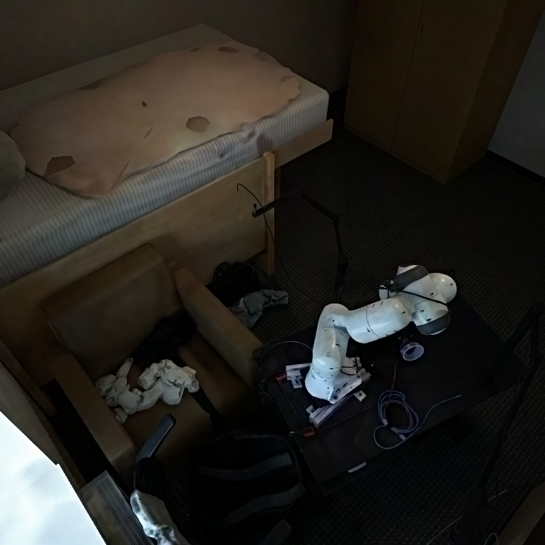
the toy at (409, 352) observed depth:
1.98 m
distance the white cloth at (168, 391) to the black bag at (219, 501):
0.54 m
the grey strap at (241, 514) / the toy at (409, 352) distance:
0.92 m
distance from the surface at (299, 205) to the surface at (470, 380):
2.05 m
additional distance the white cloth at (168, 391) beyond the grey strap at (241, 514):
0.37 m
depth at the black bag at (219, 501):
1.82 m
the surface at (470, 380) z distance from camera:
1.94 m
